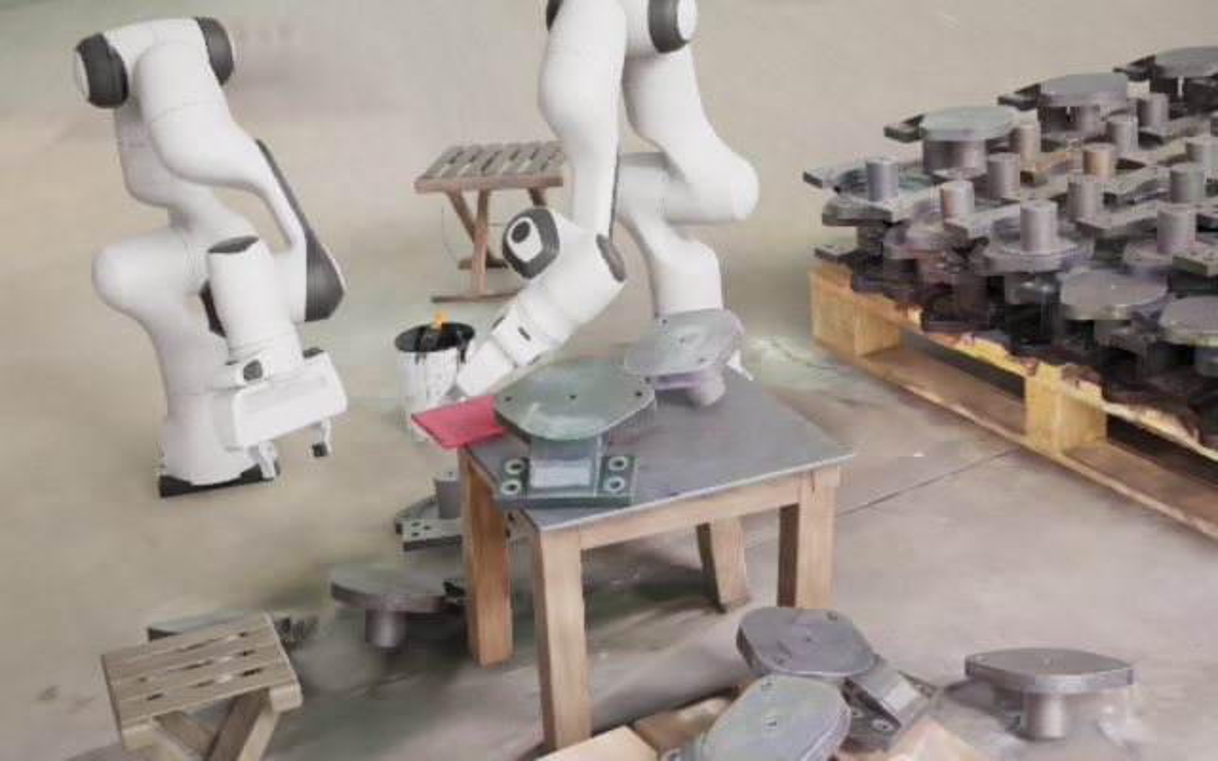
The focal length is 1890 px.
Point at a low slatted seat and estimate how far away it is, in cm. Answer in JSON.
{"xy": [263, 706], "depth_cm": 184.2}
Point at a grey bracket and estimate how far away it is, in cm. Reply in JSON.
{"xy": [566, 400], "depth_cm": 201.5}
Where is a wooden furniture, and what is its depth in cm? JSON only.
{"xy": [762, 449], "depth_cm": 203.7}
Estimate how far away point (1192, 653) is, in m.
2.159
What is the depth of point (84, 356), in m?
3.508
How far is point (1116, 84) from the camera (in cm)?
306.5
